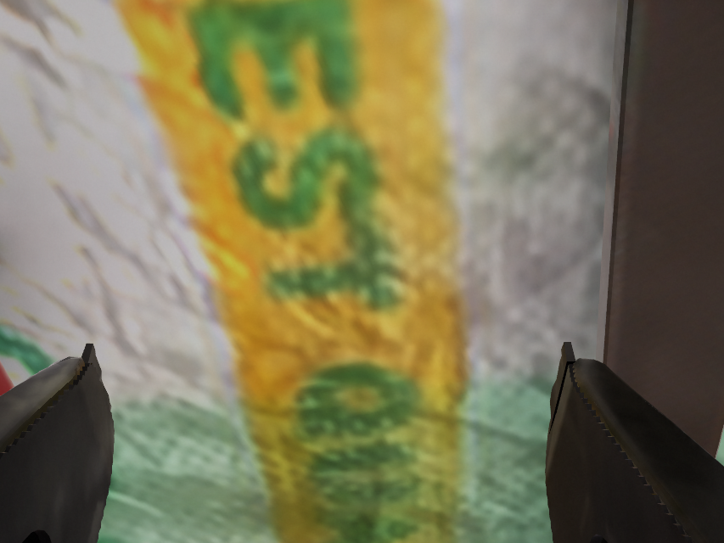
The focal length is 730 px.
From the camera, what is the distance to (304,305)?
12.7 centimetres

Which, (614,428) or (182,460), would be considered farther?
(182,460)

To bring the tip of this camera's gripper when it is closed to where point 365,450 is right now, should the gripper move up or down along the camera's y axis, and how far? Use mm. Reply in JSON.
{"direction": "down", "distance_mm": 23}

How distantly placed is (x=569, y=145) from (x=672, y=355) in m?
0.041

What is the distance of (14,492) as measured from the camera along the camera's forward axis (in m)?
0.065

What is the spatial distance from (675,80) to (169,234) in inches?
3.01

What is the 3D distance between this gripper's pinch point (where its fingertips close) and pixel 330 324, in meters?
0.044

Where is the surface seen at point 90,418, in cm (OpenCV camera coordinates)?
(-3.0, 1.6, 8.1)

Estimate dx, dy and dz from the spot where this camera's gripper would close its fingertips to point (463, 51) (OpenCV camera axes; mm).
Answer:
(18, -45, 12)

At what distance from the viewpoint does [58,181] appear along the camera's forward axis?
110 millimetres

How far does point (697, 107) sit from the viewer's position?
3.76 inches

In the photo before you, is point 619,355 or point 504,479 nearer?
point 619,355

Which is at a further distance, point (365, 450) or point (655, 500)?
point (365, 450)

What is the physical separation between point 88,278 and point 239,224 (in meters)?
0.029

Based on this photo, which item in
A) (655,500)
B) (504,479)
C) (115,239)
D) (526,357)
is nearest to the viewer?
(655,500)

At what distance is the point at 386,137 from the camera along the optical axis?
10.7cm

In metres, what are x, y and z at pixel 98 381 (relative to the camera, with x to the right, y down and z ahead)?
(-0.031, 0.013, 0.086)

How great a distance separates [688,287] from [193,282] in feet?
0.261

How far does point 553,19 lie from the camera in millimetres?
97

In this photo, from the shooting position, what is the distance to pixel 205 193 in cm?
11.2

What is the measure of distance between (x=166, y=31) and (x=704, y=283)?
87 millimetres

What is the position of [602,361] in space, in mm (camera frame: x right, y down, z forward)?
(41, 15, 125)

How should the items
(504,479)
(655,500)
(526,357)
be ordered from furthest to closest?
(504,479)
(526,357)
(655,500)

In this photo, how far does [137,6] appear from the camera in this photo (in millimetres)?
94

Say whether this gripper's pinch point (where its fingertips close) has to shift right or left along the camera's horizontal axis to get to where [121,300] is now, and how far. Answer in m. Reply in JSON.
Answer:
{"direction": "left", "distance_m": 0.037}

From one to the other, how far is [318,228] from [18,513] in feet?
0.207

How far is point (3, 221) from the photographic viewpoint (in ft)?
0.379
